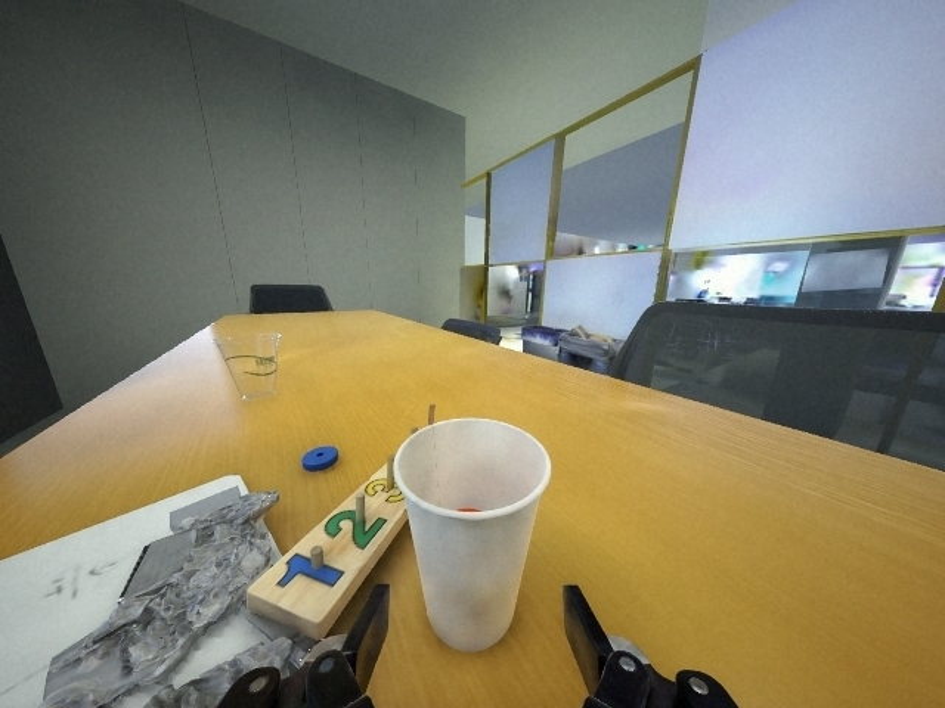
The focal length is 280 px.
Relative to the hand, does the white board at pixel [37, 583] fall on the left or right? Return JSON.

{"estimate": "left"}

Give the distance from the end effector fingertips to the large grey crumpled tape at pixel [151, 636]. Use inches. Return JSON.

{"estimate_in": 7.1}

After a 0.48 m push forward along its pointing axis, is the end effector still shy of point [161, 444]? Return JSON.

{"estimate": false}

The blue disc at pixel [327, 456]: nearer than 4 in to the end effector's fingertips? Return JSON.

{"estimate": false}

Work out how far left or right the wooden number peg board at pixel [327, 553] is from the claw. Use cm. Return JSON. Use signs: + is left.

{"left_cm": 9.9}

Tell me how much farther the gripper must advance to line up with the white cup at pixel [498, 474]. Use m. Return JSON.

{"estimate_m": 0.049}

